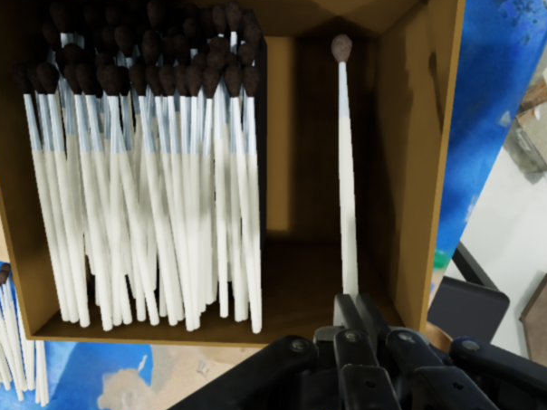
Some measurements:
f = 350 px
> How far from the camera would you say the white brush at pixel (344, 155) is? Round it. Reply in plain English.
Estimated at 18cm.
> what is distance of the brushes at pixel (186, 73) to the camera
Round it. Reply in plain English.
It's roughly 23cm from the lens.
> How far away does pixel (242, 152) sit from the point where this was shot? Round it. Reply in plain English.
About 24cm.
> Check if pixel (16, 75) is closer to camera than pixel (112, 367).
yes
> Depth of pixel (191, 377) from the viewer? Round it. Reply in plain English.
The depth is 54cm.
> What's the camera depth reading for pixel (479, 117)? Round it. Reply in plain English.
Its depth is about 42cm.
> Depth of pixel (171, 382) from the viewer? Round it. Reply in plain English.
Its depth is about 54cm.
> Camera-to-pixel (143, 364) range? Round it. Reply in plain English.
It's 53cm away.
